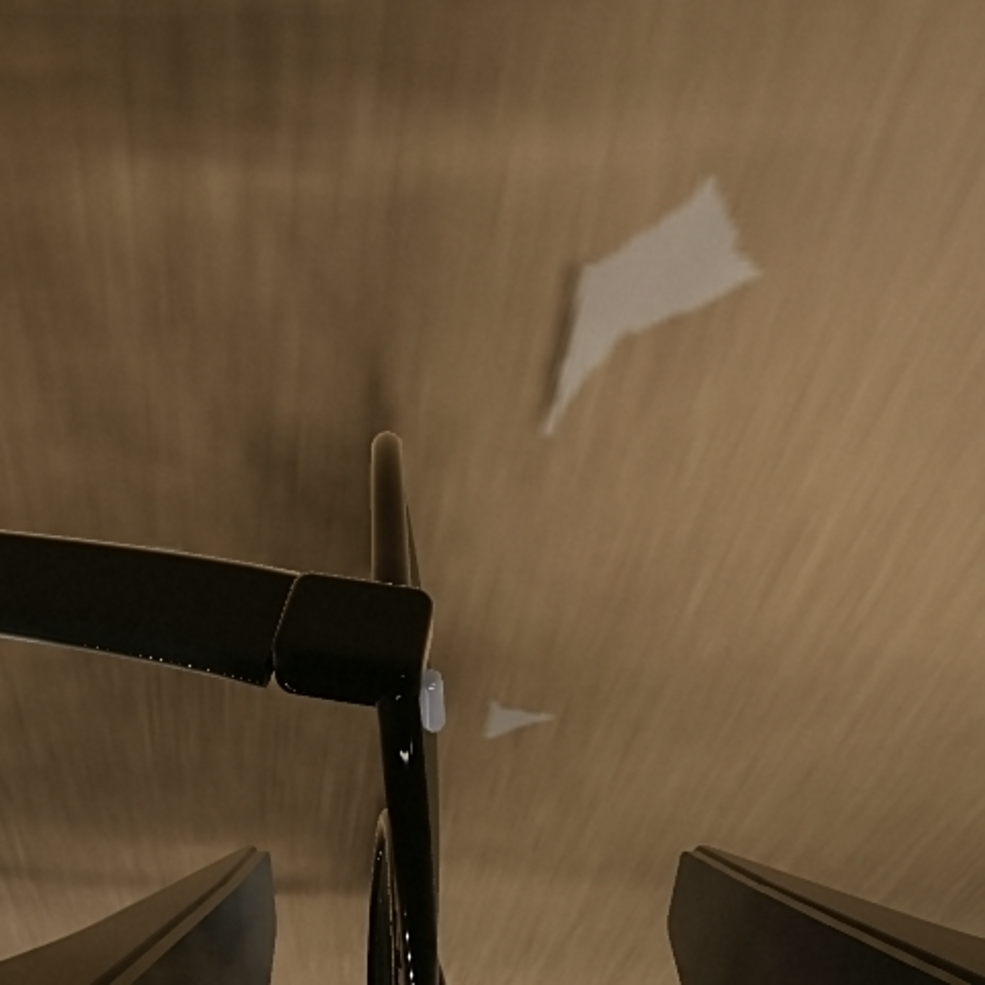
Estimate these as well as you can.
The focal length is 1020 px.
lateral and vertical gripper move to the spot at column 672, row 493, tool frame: 26 millimetres right and 19 millimetres up
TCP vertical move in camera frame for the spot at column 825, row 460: Up
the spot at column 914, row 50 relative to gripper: 38 millimetres right, 70 millimetres up and 31 millimetres forward
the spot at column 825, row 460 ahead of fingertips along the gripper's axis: 40 millimetres
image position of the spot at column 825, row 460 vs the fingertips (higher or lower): Higher
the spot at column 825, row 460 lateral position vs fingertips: 43 millimetres right
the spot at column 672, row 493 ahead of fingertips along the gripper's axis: 42 millimetres
